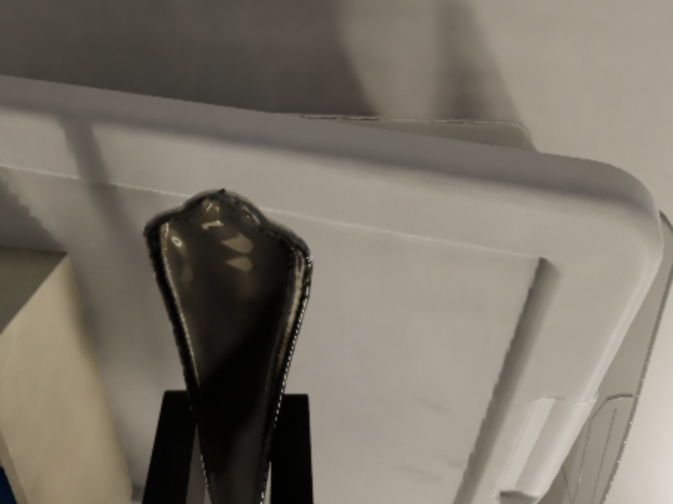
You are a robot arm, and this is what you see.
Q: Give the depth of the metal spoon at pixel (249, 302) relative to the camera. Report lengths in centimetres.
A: 9.7 centimetres.
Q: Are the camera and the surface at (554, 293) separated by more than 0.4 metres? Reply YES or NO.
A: NO.
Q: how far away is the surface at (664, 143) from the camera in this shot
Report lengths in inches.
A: 10.8 inches.
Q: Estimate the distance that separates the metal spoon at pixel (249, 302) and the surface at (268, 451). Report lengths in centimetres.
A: 3.5 centimetres.
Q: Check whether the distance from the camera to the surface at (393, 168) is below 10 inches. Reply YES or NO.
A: YES.
